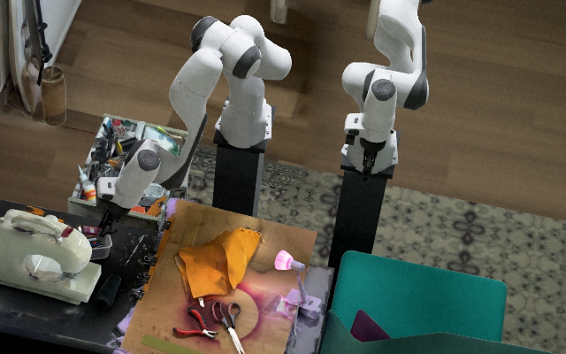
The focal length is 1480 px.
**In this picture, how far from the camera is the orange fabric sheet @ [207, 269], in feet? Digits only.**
14.4

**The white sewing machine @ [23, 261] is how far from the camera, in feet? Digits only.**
13.9

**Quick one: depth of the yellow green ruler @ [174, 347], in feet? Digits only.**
13.8

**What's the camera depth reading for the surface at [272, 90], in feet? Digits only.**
20.0

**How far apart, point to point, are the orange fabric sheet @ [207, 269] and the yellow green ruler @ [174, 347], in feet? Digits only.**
1.0

